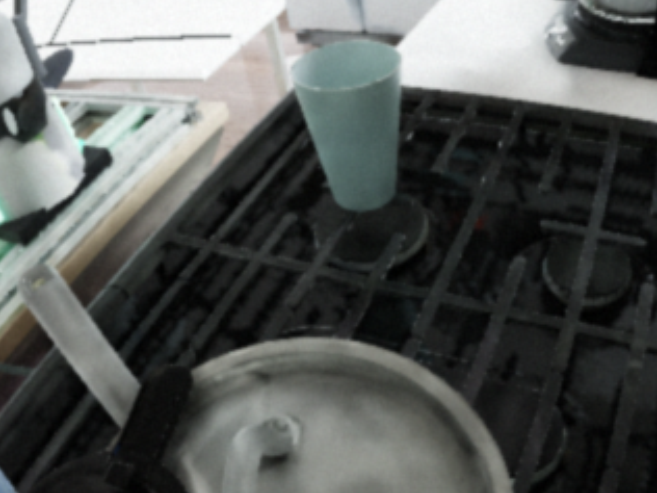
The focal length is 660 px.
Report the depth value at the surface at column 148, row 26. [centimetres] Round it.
approximately 141 cm
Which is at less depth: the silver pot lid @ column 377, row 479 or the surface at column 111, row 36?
the silver pot lid @ column 377, row 479
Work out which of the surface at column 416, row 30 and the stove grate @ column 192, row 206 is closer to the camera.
the stove grate @ column 192, row 206
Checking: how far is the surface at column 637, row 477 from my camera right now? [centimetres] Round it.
approximately 40 cm
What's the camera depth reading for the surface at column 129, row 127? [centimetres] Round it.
approximately 90 cm
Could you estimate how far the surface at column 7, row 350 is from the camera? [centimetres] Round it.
approximately 67 cm
